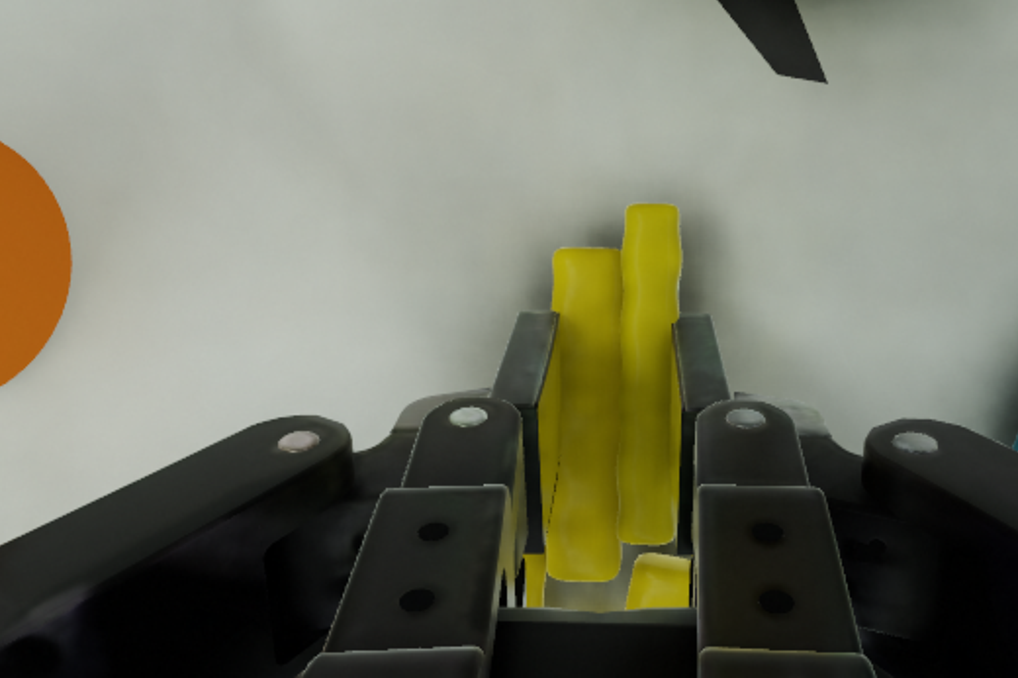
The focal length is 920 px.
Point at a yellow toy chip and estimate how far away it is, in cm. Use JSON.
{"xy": [645, 398], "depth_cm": 14.4}
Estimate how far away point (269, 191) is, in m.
0.166
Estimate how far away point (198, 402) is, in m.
0.165
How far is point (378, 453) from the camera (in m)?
0.110
